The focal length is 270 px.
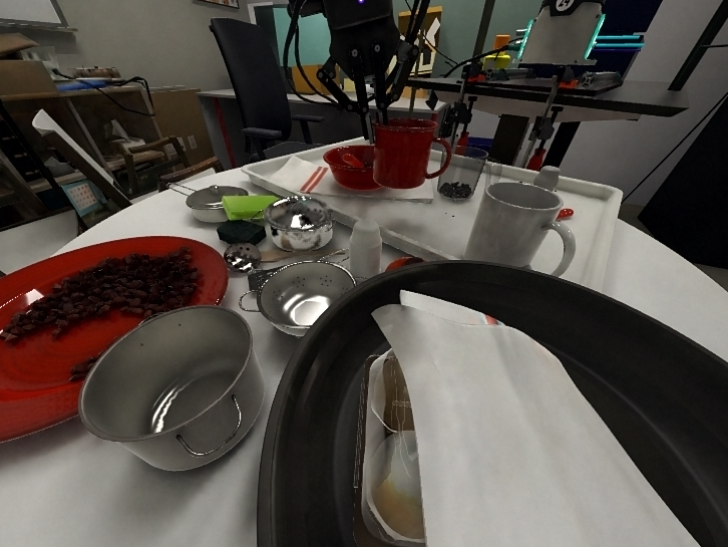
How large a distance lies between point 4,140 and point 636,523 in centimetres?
196.6

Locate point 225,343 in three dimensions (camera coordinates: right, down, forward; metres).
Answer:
(-0.123, 0.062, 0.229)

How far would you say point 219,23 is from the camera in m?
1.298

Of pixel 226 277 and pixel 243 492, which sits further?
pixel 226 277

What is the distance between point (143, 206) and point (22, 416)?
41.4cm

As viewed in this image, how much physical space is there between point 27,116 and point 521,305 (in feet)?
7.171

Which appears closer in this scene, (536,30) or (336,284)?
(336,284)

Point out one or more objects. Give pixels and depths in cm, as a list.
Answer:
- office chair [255, 79]: 153.1 cm
- red mug [408, 167]: 36.4 cm
- gray metal container [173, 366]: 21.8 cm
- white mug [517, 231]: 29.5 cm

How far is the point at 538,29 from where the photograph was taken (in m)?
0.644

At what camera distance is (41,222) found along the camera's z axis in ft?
3.237

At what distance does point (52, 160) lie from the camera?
1.204 m

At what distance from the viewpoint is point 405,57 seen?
31.4 centimetres

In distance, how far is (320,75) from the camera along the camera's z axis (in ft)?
1.040

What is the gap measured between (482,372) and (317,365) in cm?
12.5

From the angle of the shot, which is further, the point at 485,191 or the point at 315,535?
the point at 485,191

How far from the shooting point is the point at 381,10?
10.82 inches

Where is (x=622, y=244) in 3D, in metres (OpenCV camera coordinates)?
(0.403, -0.046, 0.429)

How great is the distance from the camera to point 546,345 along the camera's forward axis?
263 millimetres
